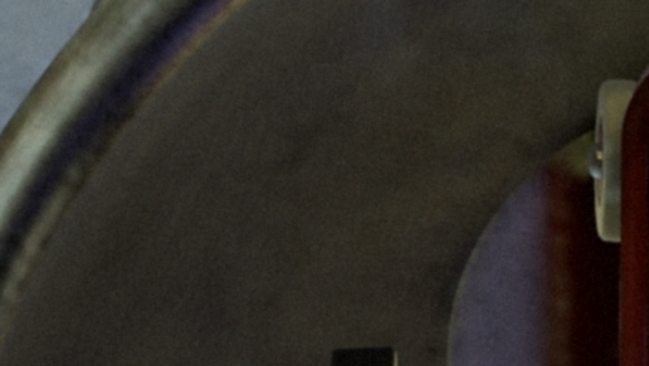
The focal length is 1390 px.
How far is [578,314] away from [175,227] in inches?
2.68

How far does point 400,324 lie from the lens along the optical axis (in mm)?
200

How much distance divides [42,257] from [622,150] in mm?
62

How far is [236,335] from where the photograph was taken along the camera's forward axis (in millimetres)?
183

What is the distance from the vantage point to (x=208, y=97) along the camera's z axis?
0.147 meters

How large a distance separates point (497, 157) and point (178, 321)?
0.165 feet

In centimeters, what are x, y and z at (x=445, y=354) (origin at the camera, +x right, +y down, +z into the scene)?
(1.8, 2.5, 20.4)

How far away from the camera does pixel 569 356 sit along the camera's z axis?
0.203 meters

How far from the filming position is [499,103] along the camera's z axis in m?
0.185

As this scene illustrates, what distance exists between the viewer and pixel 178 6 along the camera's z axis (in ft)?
0.363

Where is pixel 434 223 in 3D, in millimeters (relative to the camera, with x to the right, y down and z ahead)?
(15, 6, 194)

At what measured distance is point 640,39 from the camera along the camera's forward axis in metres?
0.182

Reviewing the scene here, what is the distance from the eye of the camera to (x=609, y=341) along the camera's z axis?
202mm

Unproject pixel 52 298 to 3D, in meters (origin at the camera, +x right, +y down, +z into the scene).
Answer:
(-0.027, 0.011, 0.140)

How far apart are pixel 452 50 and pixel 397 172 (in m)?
0.020

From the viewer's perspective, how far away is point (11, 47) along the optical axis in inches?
7.56
